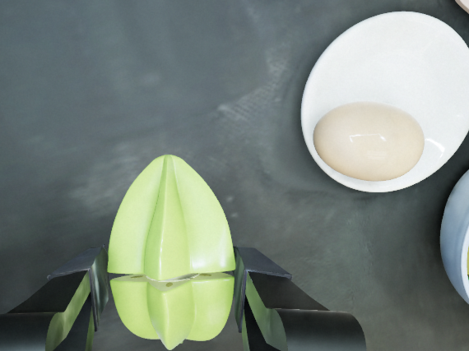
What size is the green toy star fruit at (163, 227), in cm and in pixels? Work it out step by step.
True size ≈ 7.1 cm
Endpoints: (150, 163), (187, 339)
Apparent size = √((187 − 150)² + (339 − 163)²) = 180 px
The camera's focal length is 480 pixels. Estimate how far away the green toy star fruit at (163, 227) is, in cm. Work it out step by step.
Depth = focal length × true size ÷ apparent size = 480 × 7.1 ÷ 180 = 18.9 cm
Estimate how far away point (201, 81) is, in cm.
27.5
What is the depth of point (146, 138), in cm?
28.5
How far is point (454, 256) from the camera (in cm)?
26.5
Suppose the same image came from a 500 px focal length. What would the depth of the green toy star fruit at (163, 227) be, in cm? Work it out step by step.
Depth = focal length × true size ÷ apparent size = 500 × 7.1 ÷ 180 = 19.7 cm
